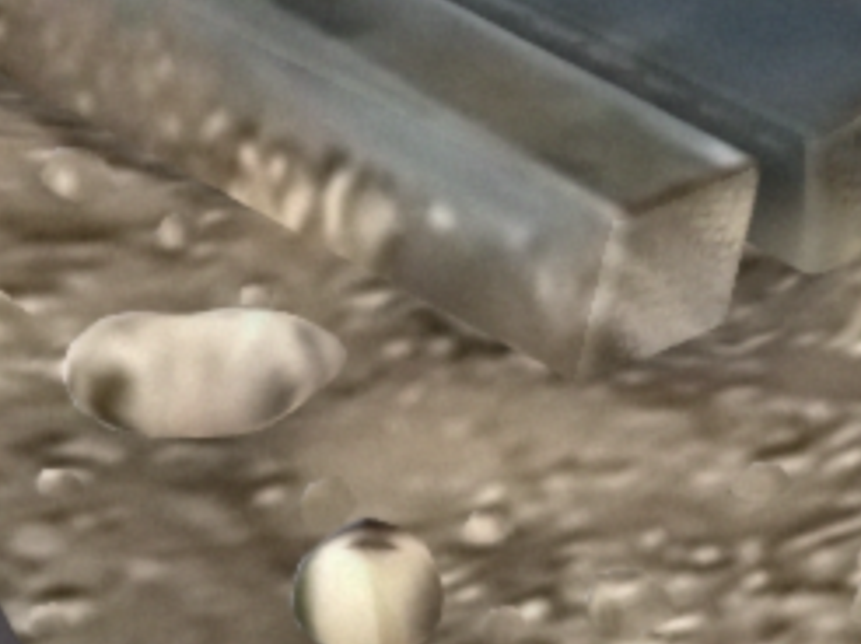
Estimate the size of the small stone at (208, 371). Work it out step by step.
Physical span ≈ 2.9 cm
Endpoints: (66, 381), (346, 363)
Span in the image = √((346 - 66)² + (381 - 363)²) = 281 px
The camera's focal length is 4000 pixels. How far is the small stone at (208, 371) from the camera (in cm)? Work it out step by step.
Depth = focal length × physical span / span in the image = 4000 × 2.9 / 281 = 41.3 cm
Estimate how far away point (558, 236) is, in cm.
42.1
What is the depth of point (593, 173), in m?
0.424
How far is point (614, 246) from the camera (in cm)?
41.7
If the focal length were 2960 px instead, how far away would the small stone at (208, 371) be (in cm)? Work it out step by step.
Depth = focal length × physical span / span in the image = 2960 × 2.9 / 281 = 30.5 cm
